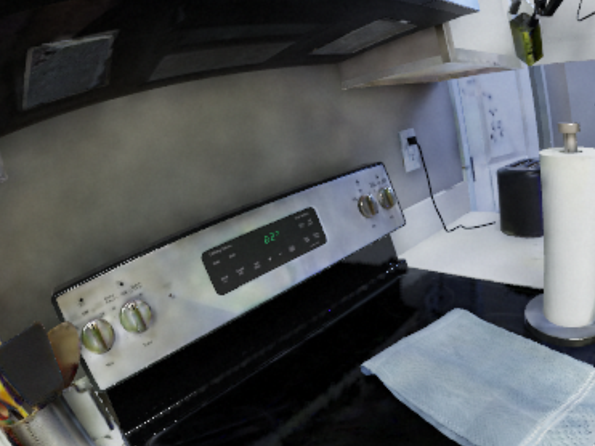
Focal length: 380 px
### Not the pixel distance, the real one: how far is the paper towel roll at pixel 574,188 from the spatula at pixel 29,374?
about 30.2 in

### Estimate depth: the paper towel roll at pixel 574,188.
about 16.9 in

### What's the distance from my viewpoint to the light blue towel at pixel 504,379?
about 17.0 in

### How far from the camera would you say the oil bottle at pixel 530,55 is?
about 28.8 in

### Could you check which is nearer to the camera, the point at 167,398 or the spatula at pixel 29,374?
the spatula at pixel 29,374

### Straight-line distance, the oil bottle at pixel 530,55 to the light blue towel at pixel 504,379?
about 29.3 in

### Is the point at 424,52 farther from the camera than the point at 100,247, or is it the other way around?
the point at 424,52

